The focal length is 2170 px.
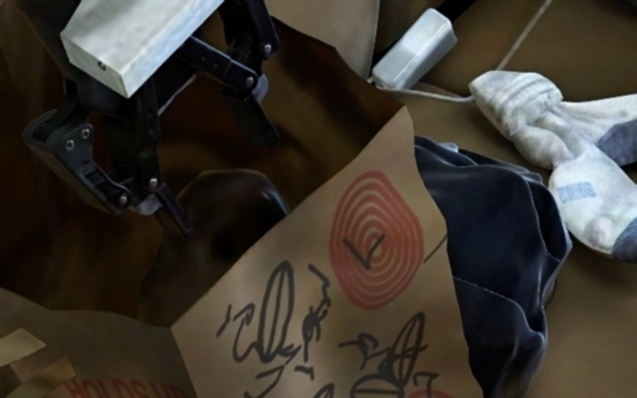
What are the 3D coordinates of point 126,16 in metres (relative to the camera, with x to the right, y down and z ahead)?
(-0.082, -0.078, 0.932)

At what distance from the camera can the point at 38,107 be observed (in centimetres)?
120.6

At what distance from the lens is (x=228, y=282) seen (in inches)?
39.21

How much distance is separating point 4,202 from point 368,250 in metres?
0.248

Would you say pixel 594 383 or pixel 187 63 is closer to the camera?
pixel 187 63

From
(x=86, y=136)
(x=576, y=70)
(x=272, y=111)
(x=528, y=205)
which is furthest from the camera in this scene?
(x=576, y=70)

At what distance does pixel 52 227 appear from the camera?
50.28 inches

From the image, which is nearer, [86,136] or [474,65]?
[86,136]

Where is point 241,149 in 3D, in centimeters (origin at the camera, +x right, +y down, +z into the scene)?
(-4.4, -2.8, 125.1)

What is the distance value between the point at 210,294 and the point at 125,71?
0.124 m

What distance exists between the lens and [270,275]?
1.031 metres

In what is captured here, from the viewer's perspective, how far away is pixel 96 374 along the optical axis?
3.404 feet

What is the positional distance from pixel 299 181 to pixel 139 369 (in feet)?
0.746

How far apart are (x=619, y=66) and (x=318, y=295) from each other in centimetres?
64.9

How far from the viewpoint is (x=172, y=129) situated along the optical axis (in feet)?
4.240

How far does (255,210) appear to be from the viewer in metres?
1.119

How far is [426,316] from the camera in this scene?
114.3cm
